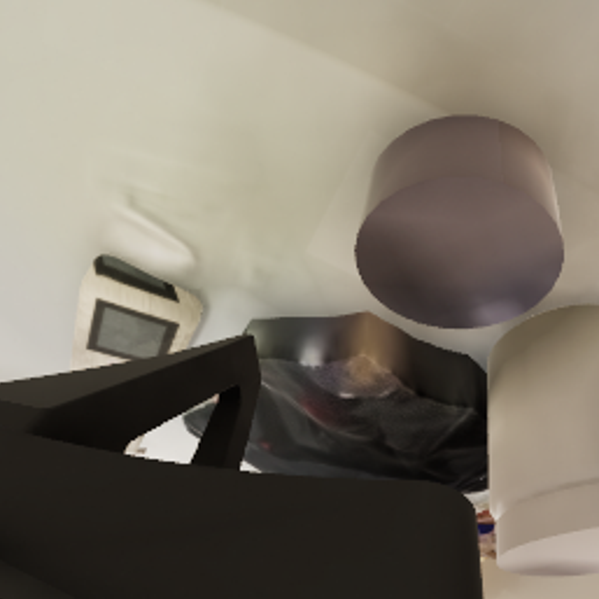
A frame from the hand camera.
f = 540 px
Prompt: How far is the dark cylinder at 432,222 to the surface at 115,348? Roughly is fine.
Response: 15 centimeters

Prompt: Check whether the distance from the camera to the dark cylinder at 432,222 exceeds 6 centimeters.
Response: yes

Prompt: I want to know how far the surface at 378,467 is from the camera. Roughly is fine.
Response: 23 centimeters

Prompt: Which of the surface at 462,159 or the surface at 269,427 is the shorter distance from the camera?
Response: the surface at 462,159

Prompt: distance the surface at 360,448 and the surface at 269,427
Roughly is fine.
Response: 4 centimeters

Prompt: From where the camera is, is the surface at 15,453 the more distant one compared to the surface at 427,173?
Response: no

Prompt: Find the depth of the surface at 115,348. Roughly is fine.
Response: 22 centimeters

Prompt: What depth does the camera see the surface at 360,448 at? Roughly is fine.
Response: 22 centimeters

